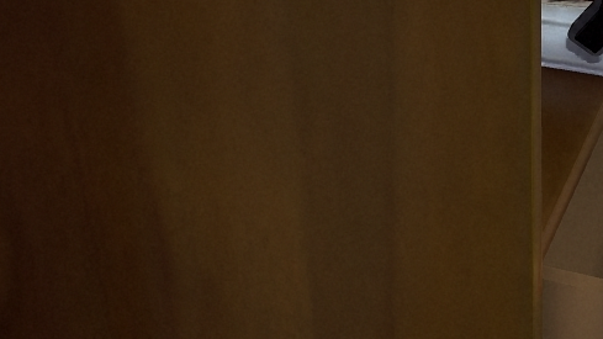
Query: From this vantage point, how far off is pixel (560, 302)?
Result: Maybe 1154mm.
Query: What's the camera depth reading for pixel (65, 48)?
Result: Pixel (65, 48) sits about 1146mm away.
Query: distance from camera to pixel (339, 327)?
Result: Roughly 1203mm.
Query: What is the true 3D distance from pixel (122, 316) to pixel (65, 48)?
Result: ~192mm
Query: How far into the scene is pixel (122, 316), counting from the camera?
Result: Close to 1270mm.
